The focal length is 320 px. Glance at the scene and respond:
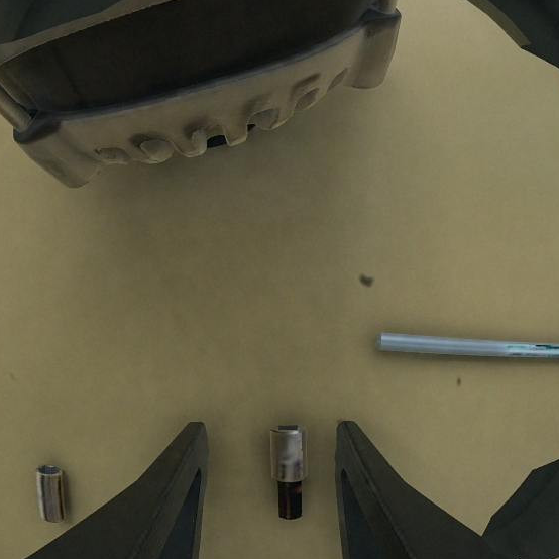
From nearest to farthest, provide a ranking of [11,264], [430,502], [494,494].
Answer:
[430,502] → [494,494] → [11,264]

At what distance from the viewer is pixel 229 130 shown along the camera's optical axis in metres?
0.072

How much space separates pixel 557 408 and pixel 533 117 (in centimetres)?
16.9

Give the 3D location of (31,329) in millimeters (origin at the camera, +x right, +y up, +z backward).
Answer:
(-113, -22, -115)

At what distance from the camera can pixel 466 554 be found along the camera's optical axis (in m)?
0.034

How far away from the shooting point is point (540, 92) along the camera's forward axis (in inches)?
5.74

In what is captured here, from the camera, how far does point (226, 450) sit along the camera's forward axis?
10.6 centimetres

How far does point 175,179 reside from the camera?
128mm

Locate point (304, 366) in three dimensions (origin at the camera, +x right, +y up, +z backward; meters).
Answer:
(0.009, -0.031, -0.112)

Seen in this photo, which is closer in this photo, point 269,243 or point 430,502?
point 430,502

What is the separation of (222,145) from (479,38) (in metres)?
0.207

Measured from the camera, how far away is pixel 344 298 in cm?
11.7

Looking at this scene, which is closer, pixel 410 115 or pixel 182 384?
pixel 182 384

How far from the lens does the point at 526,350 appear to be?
4.10 inches

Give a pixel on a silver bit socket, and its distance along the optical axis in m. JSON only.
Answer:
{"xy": [291, 440], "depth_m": 0.095}

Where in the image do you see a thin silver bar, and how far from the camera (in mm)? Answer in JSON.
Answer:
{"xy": [441, 342], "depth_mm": 107}

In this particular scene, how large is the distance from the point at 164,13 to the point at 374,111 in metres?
0.123

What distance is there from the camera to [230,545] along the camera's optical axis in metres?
0.096

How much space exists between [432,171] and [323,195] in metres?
0.054
